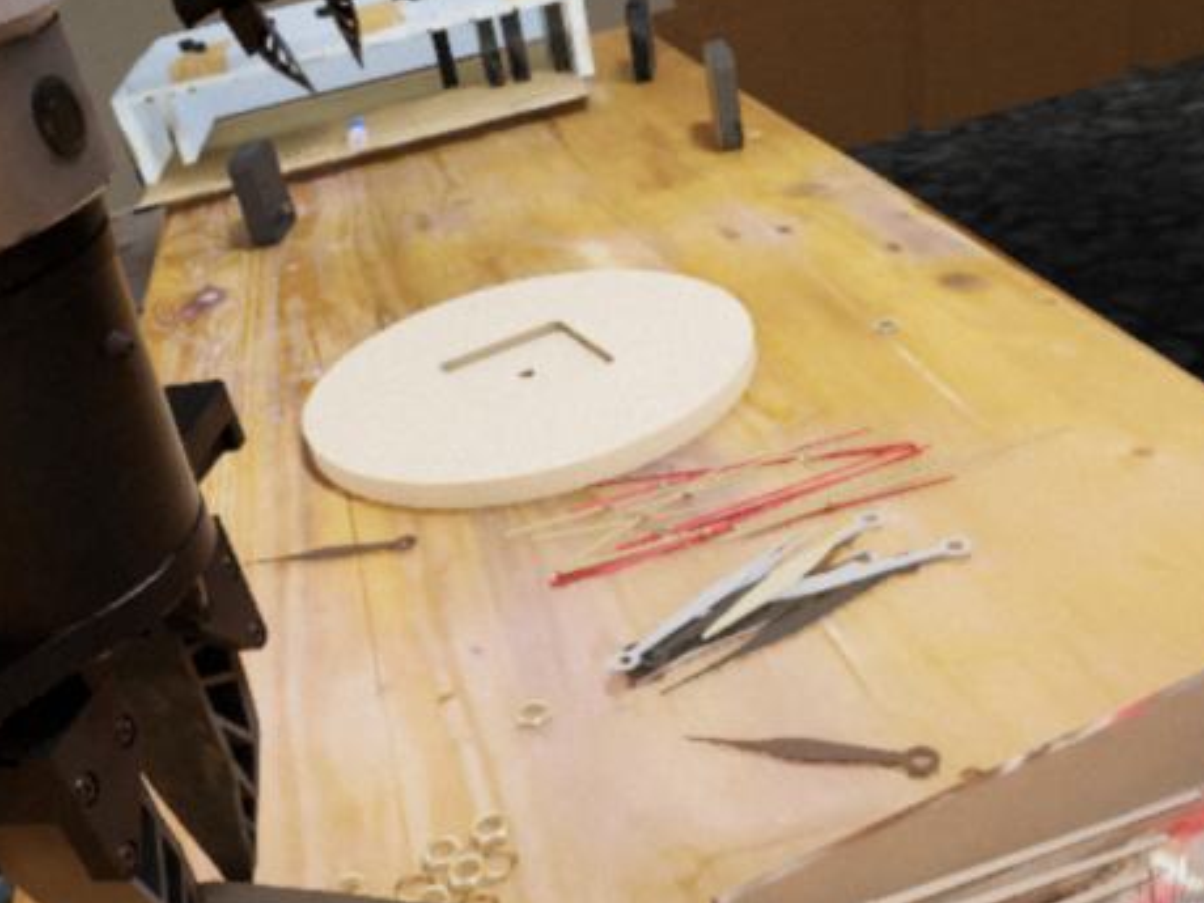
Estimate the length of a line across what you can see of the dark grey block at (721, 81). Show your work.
True size ≈ 7.0 cm
Endpoints: (717, 39), (729, 151)
Apparent size = √((729 − 717)² + (151 − 39)²) = 113 px
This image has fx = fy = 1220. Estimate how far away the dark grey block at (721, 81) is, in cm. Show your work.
Distance = focal length × true size / apparent size = 1220 × 7.0 / 113 = 75.6 cm
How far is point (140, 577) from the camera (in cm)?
20.8
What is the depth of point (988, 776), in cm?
25.3
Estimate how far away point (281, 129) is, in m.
1.061
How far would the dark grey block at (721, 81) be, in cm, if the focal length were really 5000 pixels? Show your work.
Distance = focal length × true size / apparent size = 5000 × 7.0 / 113 = 309.7 cm
